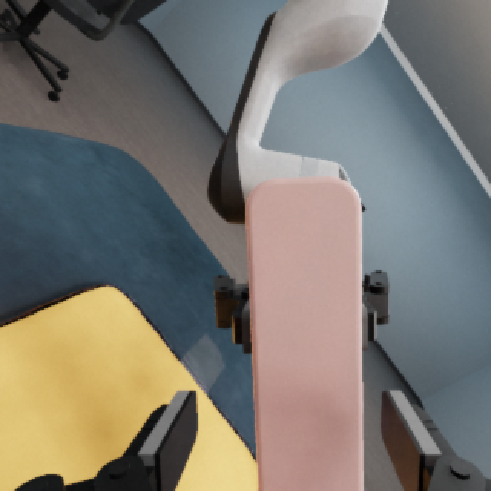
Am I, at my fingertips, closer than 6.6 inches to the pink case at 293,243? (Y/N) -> Y.
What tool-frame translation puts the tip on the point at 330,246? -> The end effector reaches the point at 330,246 with its fingertips after moving 0.7 inches right, 2.7 inches up and 0.4 inches forward.
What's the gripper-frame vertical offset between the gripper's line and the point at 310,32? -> According to the wrist camera, the point at 310,32 sits relative to the claw's center line at 11.2 inches up.
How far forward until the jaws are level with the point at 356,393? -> Moving straight along its axis, the tool tip reaches the level of the point at 356,393 after 0.4 inches.
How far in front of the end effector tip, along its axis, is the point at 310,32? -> For the fingertips to be even with the point at 310,32, the arm must advance 10.1 inches.
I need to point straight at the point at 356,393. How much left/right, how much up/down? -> In the plane perpendicular to the gripper's axis, the tool must move to align with the point at 356,393 by 1.2 inches right and 0.0 inches up.
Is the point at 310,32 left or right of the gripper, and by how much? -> I need to move sideways to line up with the point at 310,32, and the move is 1.0 inches right.
